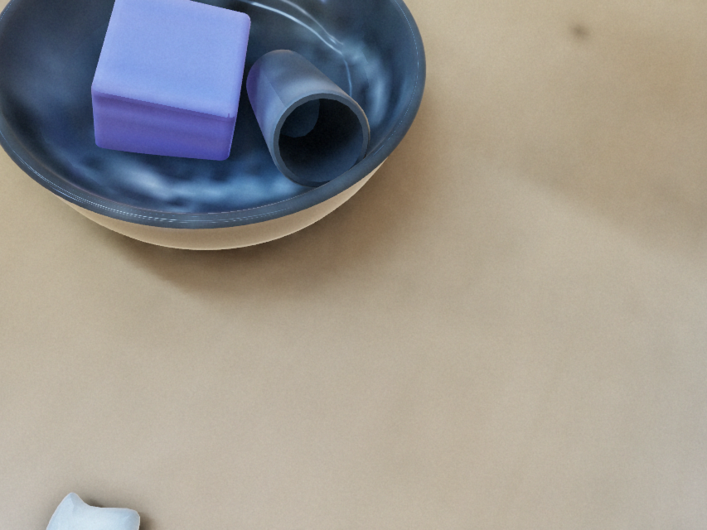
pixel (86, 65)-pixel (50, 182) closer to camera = pixel (50, 182)
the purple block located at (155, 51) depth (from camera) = 15 centimetres
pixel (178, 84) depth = 15 centimetres
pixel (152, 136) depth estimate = 15 centimetres
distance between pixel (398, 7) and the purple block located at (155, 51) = 6 centimetres
